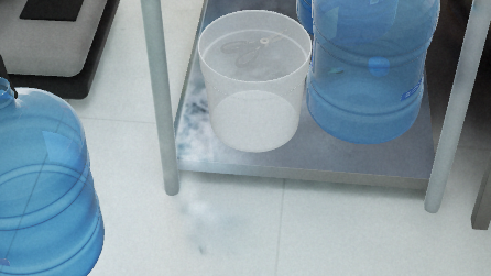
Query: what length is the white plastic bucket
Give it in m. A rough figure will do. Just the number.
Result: 0.3
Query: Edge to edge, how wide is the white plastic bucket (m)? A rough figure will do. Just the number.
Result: 0.2
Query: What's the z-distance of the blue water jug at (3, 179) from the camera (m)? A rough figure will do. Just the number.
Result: 1.3
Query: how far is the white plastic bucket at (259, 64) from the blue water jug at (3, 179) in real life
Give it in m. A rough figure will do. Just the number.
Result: 0.8
